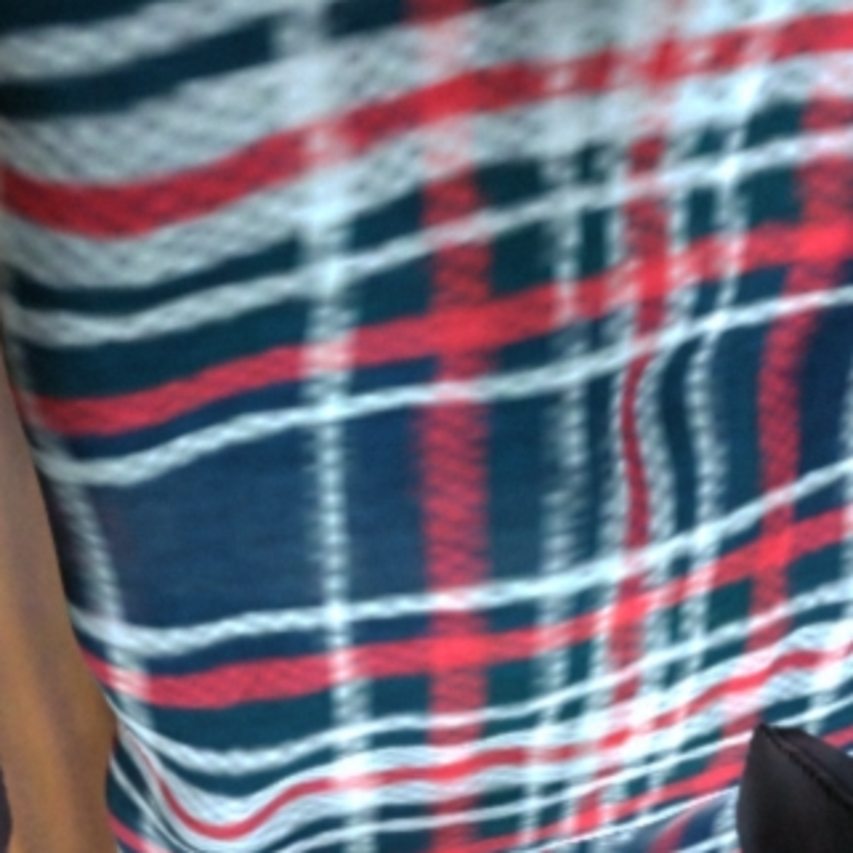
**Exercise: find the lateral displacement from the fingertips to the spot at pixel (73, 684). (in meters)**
0.043 meters to the left

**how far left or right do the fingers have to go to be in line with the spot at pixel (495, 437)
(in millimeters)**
11 millimeters to the right

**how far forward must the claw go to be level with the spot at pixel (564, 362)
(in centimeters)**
About 1.0 centimeters

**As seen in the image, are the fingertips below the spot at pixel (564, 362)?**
Yes

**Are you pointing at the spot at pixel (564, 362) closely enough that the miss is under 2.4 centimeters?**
No

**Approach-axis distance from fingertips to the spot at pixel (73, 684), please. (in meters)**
About 0.037 meters

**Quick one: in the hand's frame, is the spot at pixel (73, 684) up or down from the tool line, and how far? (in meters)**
0.019 meters down

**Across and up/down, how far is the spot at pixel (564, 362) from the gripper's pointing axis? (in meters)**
0.016 meters to the right, 0.039 meters up

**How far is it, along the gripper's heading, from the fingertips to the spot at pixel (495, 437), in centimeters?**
About 1.0 centimeters

